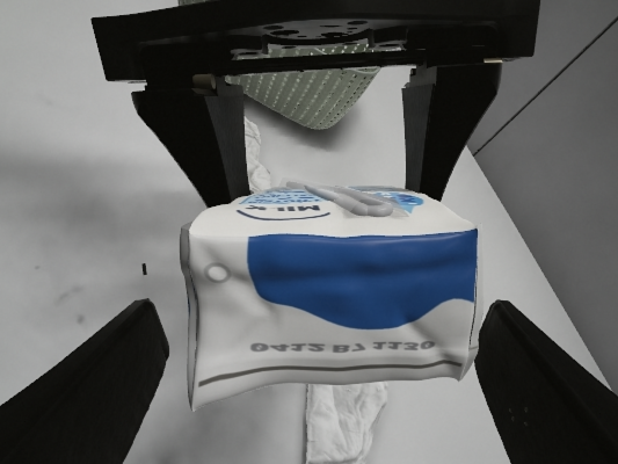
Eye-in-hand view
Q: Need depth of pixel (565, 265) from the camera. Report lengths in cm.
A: 42.1 cm.
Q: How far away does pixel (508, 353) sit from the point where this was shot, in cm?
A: 7.9 cm.
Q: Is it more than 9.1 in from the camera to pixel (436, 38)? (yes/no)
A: No.
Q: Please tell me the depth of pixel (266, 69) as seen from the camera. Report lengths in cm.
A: 12.8 cm.
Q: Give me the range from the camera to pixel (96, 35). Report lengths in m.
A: 0.122 m.
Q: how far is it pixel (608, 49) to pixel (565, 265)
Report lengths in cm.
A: 24.5 cm.
